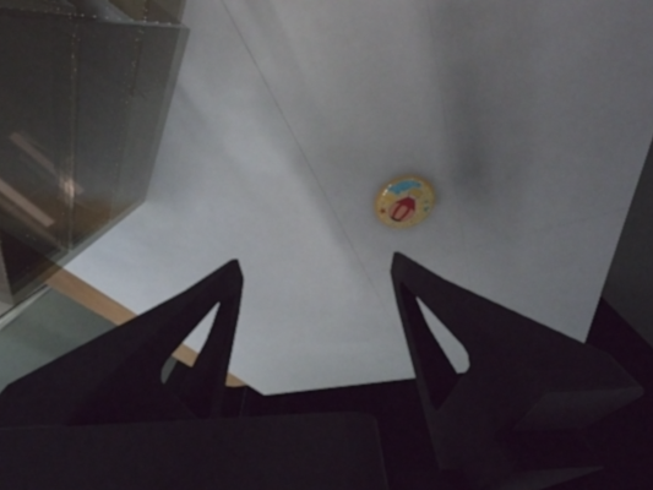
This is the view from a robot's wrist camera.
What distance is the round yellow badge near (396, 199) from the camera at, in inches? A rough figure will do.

7

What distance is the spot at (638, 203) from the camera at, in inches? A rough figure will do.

31

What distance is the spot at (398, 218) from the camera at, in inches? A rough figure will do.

7

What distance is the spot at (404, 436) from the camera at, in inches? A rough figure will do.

38

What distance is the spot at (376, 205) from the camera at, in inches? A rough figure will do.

7

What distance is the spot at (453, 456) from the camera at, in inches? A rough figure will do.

3

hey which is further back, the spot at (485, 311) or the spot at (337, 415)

spot at (485, 311)

